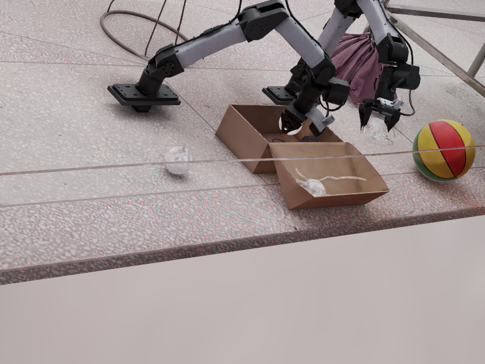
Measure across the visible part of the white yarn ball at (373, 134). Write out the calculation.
Real size ≈ 7.3 cm
Edge pixels: (364, 139), (387, 129)
Size in pixels = √((387 - 364)² + (139 - 129)²) = 25 px
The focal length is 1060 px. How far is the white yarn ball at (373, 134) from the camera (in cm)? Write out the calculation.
Depth = focal length × real size / size in pixels = 1060 × 7.3 / 25 = 309.5 cm
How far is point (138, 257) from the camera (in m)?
2.404
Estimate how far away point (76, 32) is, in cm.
326.7
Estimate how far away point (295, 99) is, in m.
3.128
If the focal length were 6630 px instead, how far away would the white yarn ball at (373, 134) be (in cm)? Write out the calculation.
Depth = focal length × real size / size in pixels = 6630 × 7.3 / 25 = 1936.0 cm
